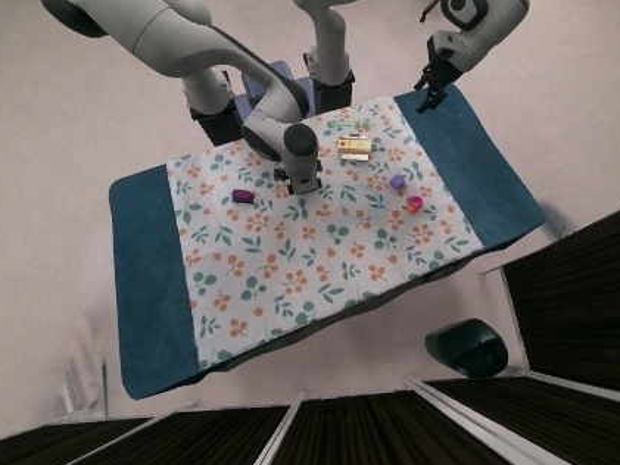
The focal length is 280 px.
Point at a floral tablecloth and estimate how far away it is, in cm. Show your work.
Pixel: (267, 258)
Edges: (184, 272), (434, 167)
Span in the image = √((434 - 184)² + (272 - 167)²) = 271 px
Physical span ≈ 91.0 cm
Distance from the camera = focal length · physical span / span in the image = 280 · 91.0 / 271 = 94.0 cm
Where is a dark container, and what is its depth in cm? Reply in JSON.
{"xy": [482, 349], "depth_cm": 115.2}
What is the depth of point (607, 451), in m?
0.501
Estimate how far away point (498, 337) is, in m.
1.187
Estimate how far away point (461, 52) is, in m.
0.674
